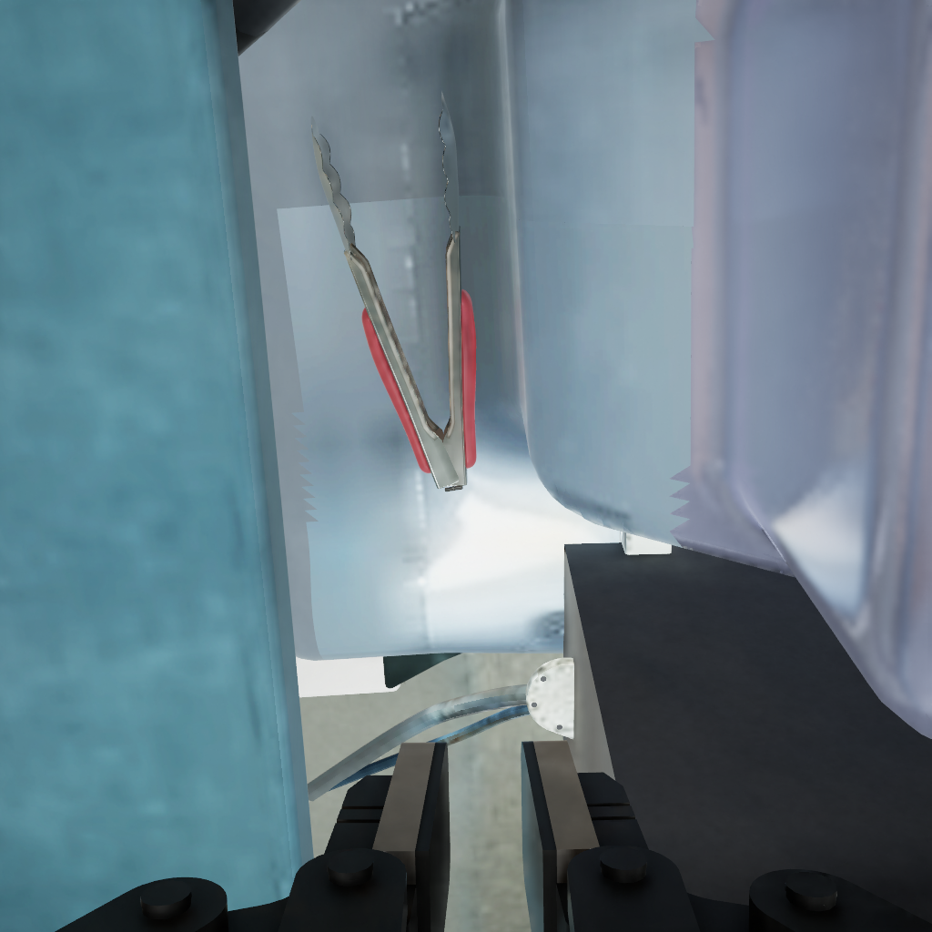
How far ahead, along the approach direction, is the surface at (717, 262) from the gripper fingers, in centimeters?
23.9 cm.

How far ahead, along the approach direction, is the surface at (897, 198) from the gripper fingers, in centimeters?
8.5 cm.

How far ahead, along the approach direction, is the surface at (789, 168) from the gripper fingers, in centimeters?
16.1 cm.

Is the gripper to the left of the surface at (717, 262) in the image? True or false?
True.

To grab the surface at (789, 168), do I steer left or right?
Right.

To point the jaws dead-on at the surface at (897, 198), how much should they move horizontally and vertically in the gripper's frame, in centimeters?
Right by 9.0 cm, up by 10.2 cm.

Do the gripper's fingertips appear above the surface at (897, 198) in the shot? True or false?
False.

